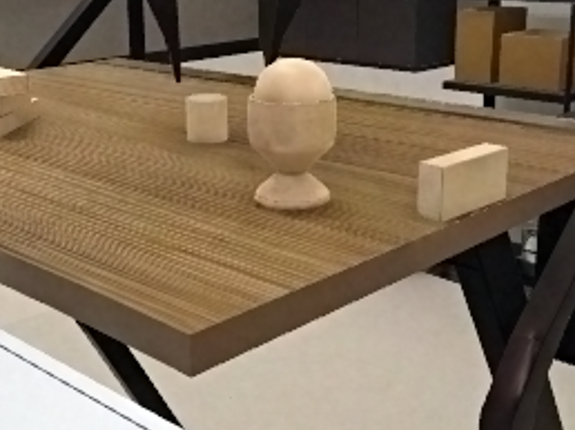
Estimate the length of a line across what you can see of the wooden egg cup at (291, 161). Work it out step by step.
Actual span ≈ 5.7 cm
Edges: (291, 104), (291, 209)
Span in pixels = 209 − 104 = 105 px
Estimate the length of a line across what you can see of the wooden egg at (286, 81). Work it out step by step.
Actual span ≈ 3.7 cm
Edges: (256, 81), (327, 81)
Span in pixels = 327 − 256 = 71 px
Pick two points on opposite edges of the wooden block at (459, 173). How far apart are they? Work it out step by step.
Actual span ≈ 3.3 cm
Edges: (453, 151), (471, 211)
Span in pixels = √((471 − 453)² + (211 − 151)²) = 63 px
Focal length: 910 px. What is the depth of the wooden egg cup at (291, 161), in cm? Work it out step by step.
Depth = focal length × actual span / span in pixels = 910 × 5.7 / 105 = 49.4 cm
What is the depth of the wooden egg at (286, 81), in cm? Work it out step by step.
Depth = focal length × actual span / span in pixels = 910 × 3.7 / 71 = 47.4 cm
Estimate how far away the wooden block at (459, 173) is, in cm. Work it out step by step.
Depth = focal length × actual span / span in pixels = 910 × 3.3 / 63 = 47.7 cm
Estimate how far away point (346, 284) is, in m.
0.406
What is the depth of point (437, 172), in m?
0.459
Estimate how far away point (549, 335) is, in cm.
52.0
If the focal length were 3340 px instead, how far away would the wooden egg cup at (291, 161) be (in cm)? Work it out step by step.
Depth = focal length × actual span / span in pixels = 3340 × 5.7 / 105 = 181.3 cm
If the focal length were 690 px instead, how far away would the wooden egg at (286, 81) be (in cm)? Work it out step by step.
Depth = focal length × actual span / span in pixels = 690 × 3.7 / 71 = 36.0 cm
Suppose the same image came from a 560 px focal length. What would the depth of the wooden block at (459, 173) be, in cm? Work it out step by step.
Depth = focal length × actual span / span in pixels = 560 × 3.3 / 63 = 29.3 cm
